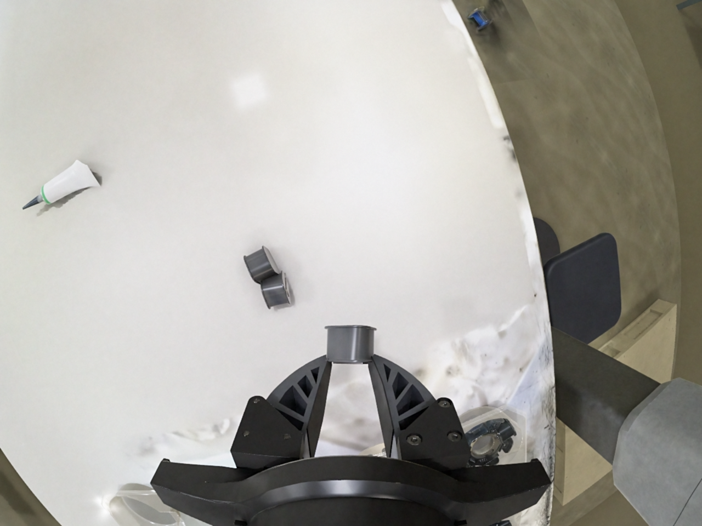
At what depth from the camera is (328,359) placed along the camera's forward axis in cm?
17.4

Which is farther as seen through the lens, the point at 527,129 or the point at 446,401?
the point at 527,129

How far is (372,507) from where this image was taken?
6.8cm

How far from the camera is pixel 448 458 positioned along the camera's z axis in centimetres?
9.8

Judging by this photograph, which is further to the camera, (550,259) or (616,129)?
(616,129)

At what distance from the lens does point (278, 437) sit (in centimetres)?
10.7

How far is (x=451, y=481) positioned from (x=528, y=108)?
1454 mm

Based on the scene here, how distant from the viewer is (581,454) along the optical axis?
1.315 m

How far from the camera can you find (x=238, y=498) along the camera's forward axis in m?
0.082

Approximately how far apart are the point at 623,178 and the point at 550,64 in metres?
0.683

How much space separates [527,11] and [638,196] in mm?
1095

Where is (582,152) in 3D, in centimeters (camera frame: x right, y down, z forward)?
(105.2, -50.4, 119.9)

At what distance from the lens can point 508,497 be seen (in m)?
0.085

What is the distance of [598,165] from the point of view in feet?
4.002

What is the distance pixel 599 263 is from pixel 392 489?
97.0 centimetres

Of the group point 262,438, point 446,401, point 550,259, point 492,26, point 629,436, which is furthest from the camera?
point 492,26

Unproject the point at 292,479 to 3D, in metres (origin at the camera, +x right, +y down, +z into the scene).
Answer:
(-0.016, 0.059, 0.077)
